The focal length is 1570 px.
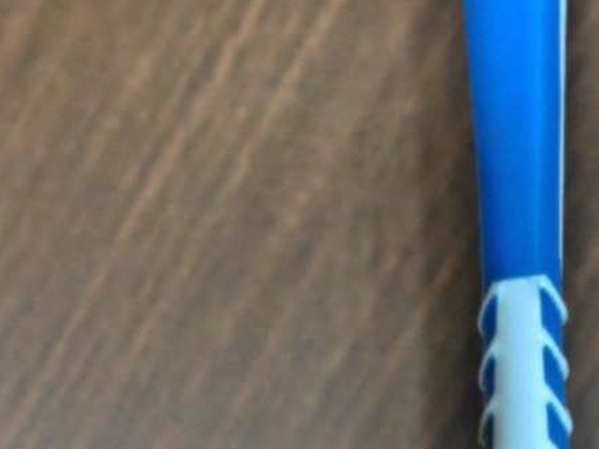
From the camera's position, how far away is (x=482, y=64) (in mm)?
133

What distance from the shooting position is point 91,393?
0.148 meters

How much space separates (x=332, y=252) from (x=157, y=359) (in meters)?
0.019

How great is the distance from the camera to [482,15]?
0.134 metres

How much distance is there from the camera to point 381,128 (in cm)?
14.5

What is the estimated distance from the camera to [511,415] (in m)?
0.128

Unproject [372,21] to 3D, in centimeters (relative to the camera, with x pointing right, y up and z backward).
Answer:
(0.7, 1.9, -14.6)

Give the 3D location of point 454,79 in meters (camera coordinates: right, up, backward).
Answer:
(0.014, 0.013, -0.144)

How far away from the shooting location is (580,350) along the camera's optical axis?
13.9 centimetres

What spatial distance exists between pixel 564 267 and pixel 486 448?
2.0 cm

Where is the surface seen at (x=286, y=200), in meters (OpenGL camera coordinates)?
(-0.001, 0.002, -0.146)

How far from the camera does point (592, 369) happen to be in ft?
0.455

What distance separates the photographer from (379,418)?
0.142 m

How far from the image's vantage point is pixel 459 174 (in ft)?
0.469
